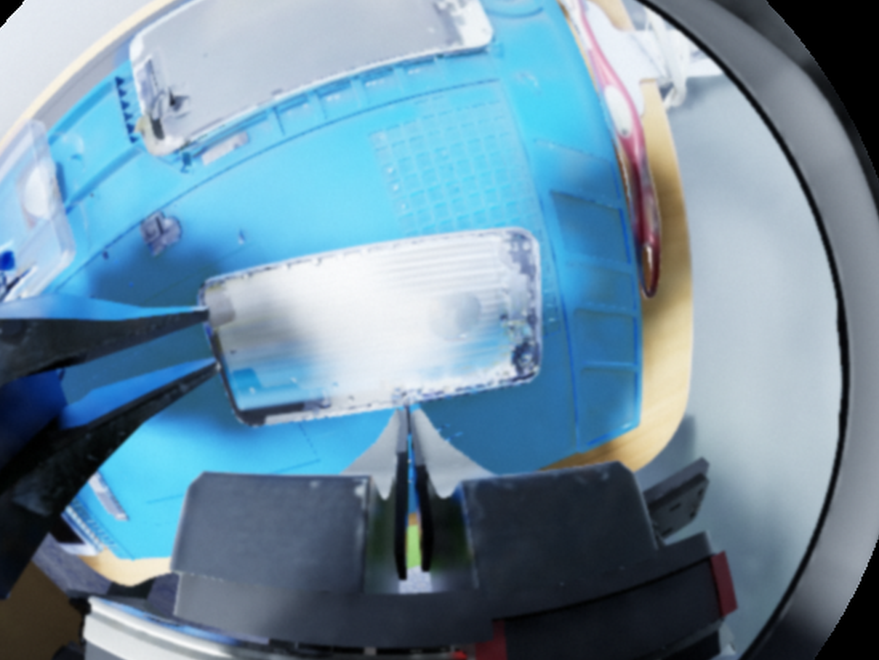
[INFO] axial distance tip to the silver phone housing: 0.04m
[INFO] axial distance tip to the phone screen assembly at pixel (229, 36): 0.08m
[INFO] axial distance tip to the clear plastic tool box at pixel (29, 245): 0.05m
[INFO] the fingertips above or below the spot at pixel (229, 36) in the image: below
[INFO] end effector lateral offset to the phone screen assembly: left 0.07m
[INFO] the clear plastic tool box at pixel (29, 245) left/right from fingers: left 0.21m
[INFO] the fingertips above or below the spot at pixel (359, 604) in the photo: above
